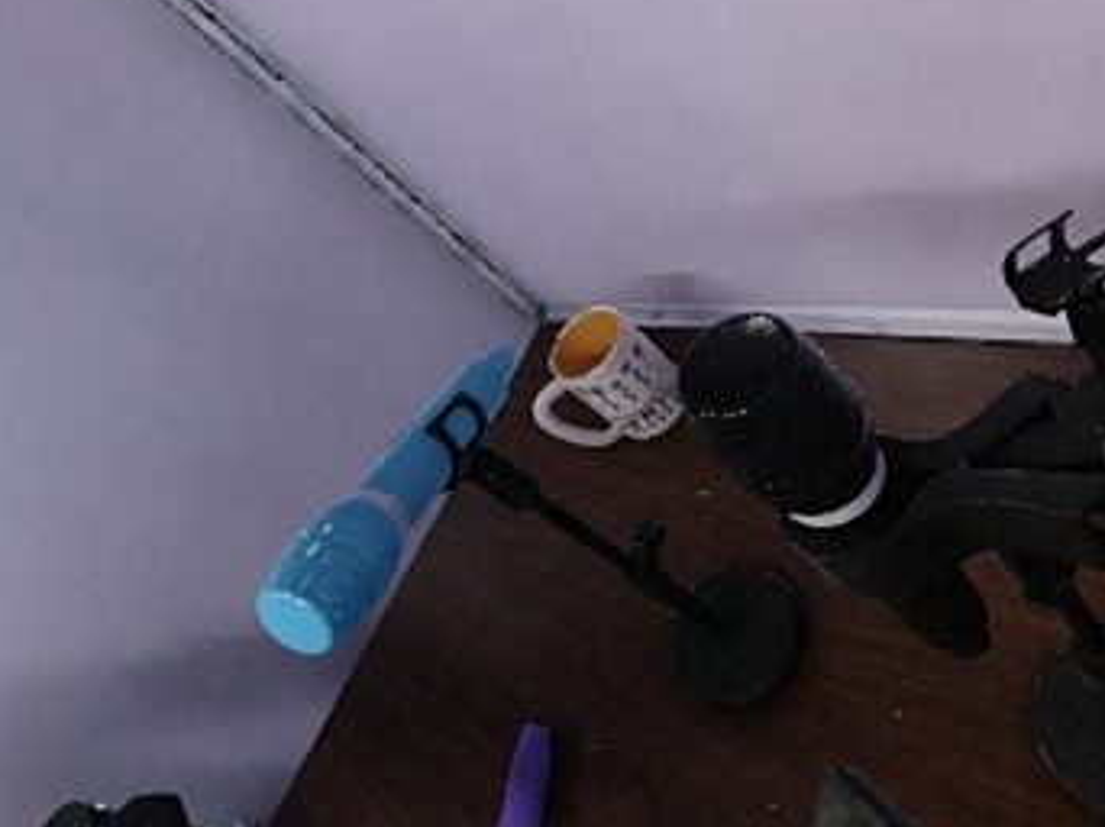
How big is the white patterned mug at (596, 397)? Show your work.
Real span ≈ 13.3 cm
Endpoints: (559, 435), (652, 342)
Apparent span = √((652 - 559)² + (435 - 342)²) = 132 px
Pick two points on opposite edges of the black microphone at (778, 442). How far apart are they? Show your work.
Real span ≈ 4.4 cm
Endpoints: (730, 478), (856, 386)
Apparent span = √((856 - 730)² + (478 - 386)²) = 156 px
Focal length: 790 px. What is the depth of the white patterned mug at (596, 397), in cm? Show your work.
Depth = focal length × real span / apparent span = 790 × 13.3 / 132 = 79.6 cm
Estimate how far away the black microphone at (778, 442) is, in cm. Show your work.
Depth = focal length × real span / apparent span = 790 × 4.4 / 156 = 22.3 cm
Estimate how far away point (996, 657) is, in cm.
51.1
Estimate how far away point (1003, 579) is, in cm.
53.2
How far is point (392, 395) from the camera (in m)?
0.998
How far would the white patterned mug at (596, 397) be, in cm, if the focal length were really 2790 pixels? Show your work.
Depth = focal length × real span / apparent span = 2790 × 13.3 / 132 = 281.1 cm
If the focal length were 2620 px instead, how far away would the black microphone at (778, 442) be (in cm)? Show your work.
Depth = focal length × real span / apparent span = 2620 × 4.4 / 156 = 73.9 cm
